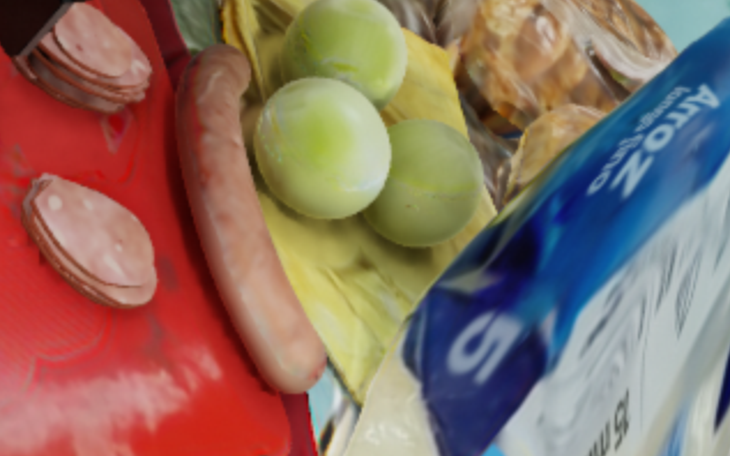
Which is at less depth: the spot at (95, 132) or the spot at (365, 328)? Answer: spot at (95, 132)
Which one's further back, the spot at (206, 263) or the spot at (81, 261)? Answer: spot at (206, 263)
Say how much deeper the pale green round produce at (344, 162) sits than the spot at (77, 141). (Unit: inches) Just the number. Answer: 2.8
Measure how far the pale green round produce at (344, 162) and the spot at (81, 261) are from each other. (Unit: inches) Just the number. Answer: 6.4
